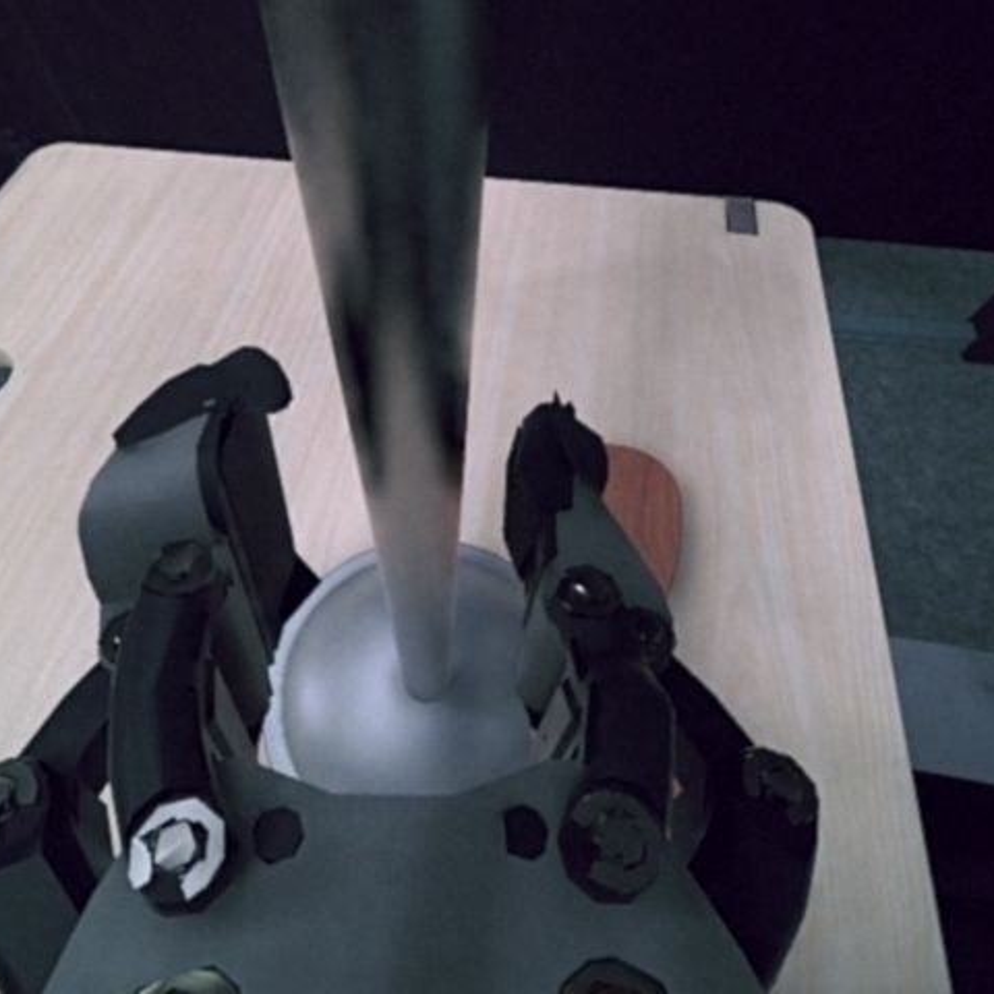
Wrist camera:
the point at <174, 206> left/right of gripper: Left
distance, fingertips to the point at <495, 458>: 21.6 cm
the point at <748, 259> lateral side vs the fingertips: Right
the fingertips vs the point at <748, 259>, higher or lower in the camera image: Lower
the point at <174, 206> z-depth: 47.2 cm
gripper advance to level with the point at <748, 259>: 29.1 cm
